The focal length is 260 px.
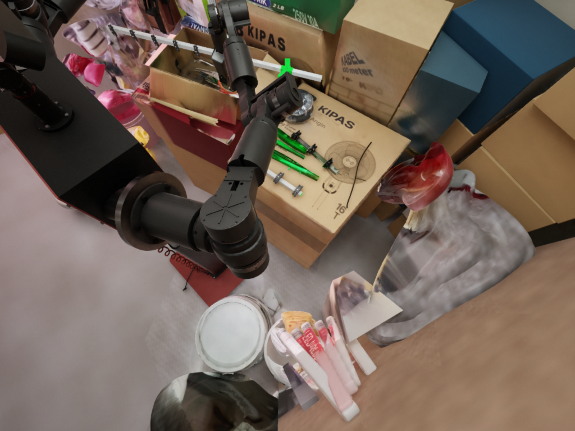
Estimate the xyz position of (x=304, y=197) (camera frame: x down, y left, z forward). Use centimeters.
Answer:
(-6.6, -6.4, 98.5)

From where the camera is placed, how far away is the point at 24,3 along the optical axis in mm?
625

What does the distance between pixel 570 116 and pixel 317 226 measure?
80.2cm

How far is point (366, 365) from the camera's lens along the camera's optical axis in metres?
0.914

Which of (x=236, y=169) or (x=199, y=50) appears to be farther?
(x=199, y=50)

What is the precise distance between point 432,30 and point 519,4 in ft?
1.180

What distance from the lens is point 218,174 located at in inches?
60.75

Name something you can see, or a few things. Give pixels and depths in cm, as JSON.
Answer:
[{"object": "lamp tube", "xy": [291, 345], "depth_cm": 105.6}, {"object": "green plastic holder", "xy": [301, 150], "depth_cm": 104.6}, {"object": "white bucket", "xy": [218, 342], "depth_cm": 136.2}]

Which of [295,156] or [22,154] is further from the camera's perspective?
[295,156]

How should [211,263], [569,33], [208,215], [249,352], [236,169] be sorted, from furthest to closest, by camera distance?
[211,263] → [249,352] → [569,33] → [236,169] → [208,215]

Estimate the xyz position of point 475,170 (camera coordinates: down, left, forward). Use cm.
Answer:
(-18.8, -79.4, 111.2)

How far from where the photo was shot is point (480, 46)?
86.4 centimetres

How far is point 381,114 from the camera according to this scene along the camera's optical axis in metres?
1.100

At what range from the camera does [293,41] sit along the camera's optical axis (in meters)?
1.029

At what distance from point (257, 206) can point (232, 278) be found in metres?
0.716

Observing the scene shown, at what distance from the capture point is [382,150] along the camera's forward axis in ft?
3.502

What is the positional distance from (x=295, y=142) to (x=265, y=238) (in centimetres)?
67.4

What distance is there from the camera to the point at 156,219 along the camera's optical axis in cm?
49.2
